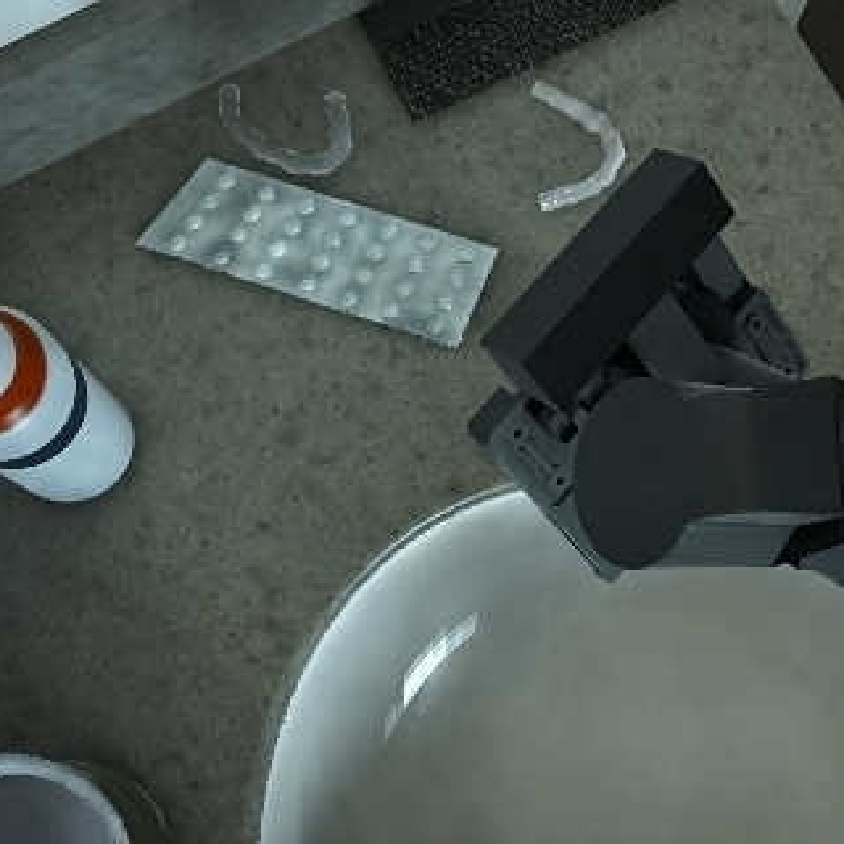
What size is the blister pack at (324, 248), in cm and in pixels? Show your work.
Physical size ≈ 14.6 cm
Edges: (171, 199), (476, 298)
Apparent size = √((476 - 171)² + (298 - 199)²) = 321 px
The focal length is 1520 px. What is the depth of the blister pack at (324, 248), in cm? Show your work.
Distance from the camera = focal length × physical size / apparent size = 1520 × 14.6 / 321 = 69.1 cm
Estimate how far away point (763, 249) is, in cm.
72.1
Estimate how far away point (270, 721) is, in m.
0.656
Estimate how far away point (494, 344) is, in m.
0.487
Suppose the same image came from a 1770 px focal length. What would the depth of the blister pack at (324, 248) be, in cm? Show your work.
Distance from the camera = focal length × physical size / apparent size = 1770 × 14.6 / 321 = 80.5 cm
